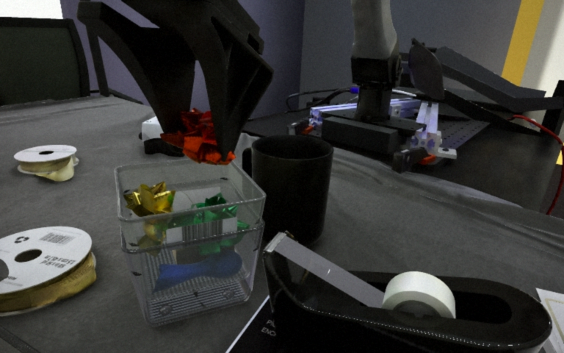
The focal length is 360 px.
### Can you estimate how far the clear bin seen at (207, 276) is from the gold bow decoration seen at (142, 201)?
74 mm

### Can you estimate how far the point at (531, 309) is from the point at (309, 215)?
198 mm

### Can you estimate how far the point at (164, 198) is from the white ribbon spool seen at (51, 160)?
365 mm

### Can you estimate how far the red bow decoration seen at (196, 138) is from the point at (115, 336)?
158 mm

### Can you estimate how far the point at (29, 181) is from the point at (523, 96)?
1055 mm

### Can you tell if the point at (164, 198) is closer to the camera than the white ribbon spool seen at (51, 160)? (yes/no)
yes

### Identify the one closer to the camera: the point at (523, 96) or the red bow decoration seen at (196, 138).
the red bow decoration seen at (196, 138)

